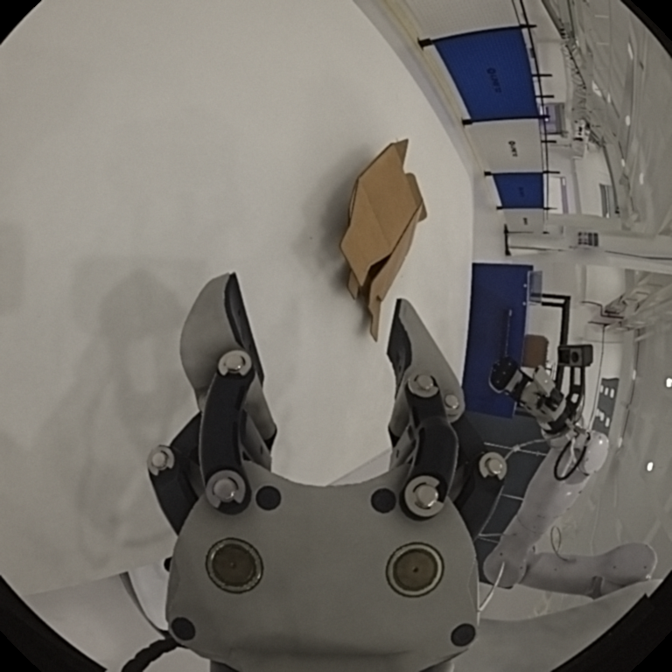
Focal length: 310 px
- What depth would a depth sensor at the camera report for the clear plastic box at (x=537, y=290) in inches? Round it.
- 26 in
- In this picture, how far from the camera is the spot at (x=109, y=130) in inches? Round it.
- 4 in
- Camera distance of the spot at (x=567, y=456) in inches? Round it.
- 16 in
- what is distance of the spot at (x=135, y=363) to the camera
Answer in inches. Round it.
- 5 in
- Depth of the spot at (x=120, y=234) from the viewer in inches? Round it.
- 5 in
- From the camera, how far is the brown box at (x=535, y=352) in inches? Round it.
- 27 in
- Please report the distance between the lens and the brown cardboard carton at (x=374, y=250). Answer in inches. Round it.
- 9 in
